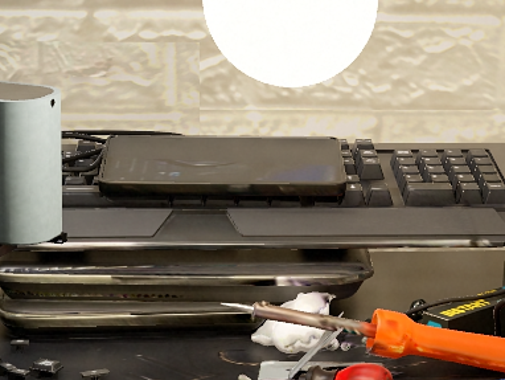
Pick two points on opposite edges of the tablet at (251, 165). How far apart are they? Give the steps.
Real size ≈ 16.7 cm
Endpoints: (102, 165), (343, 165)
Size in the image = 343 - 102 = 241 px
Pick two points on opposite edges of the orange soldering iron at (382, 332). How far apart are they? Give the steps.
Real size ≈ 3.0 cm
Endpoints: (378, 355), (387, 309)
Size in the image = √((387 - 378)² + (355 - 309)²) = 47 px
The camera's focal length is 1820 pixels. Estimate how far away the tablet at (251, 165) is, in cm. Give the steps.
Depth = focal length · real size / size in the image = 1820 · 16.7 / 241 = 126.1 cm
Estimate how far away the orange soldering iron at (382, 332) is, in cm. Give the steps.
Depth = focal length · real size / size in the image = 1820 · 3.0 / 47 = 116.2 cm
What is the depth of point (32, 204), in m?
1.01
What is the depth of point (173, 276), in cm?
121.8
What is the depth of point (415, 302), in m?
1.28
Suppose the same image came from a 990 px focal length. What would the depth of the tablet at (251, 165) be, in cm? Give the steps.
Depth = focal length · real size / size in the image = 990 · 16.7 / 241 = 68.6 cm
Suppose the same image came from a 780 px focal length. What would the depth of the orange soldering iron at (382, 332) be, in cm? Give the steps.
Depth = focal length · real size / size in the image = 780 · 3.0 / 47 = 49.8 cm
